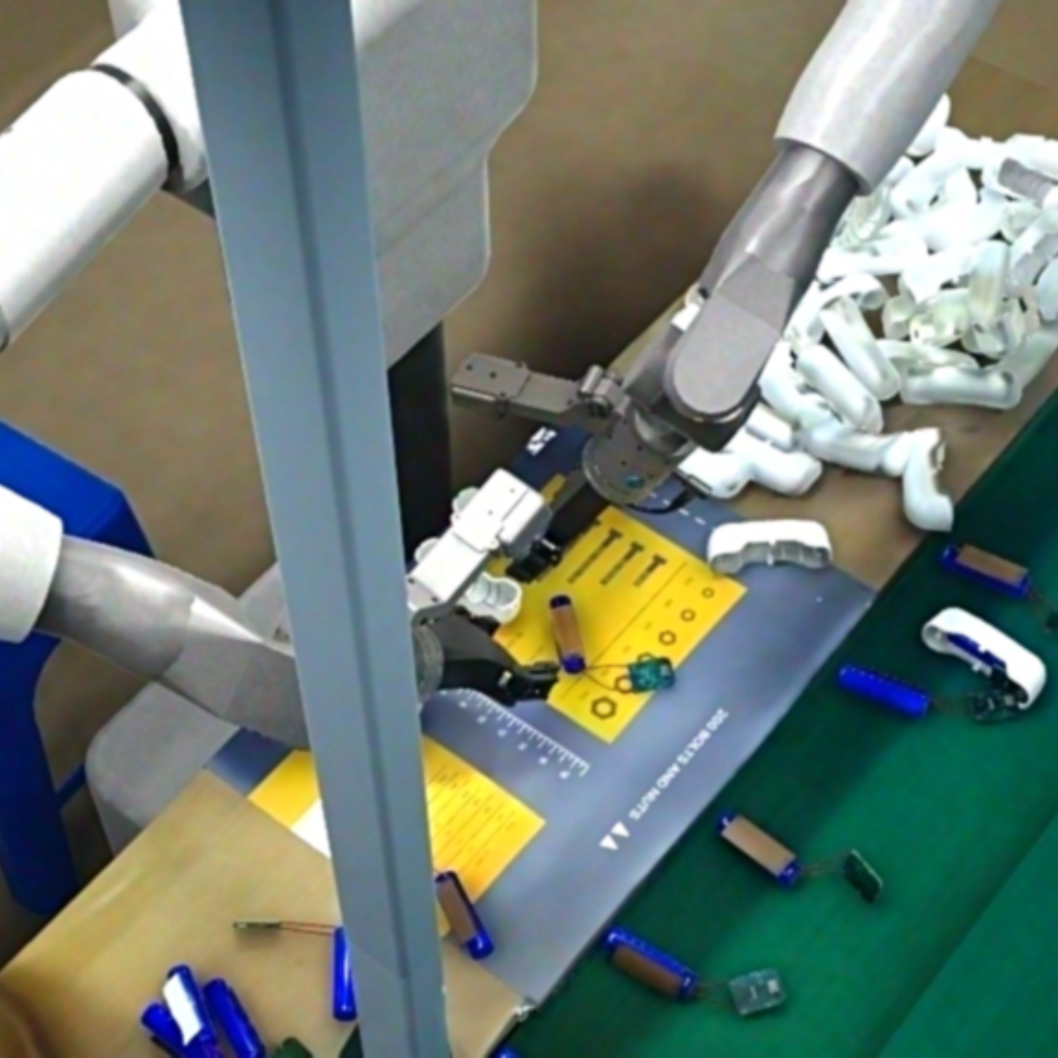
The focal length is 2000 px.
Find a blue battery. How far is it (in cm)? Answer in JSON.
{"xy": [647, 963], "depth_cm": 140.8}
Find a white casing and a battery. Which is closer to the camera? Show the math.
White casing: pixel (779, 539), depth ≈ 160.0 cm
Battery: pixel (234, 1016), depth ≈ 141.0 cm
Comparison: 141.0 < 160.0
Closer: battery
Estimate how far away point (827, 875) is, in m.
1.457
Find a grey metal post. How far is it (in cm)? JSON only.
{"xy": [342, 619], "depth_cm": 88.8}
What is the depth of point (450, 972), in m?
1.433
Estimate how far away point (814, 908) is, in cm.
144.2
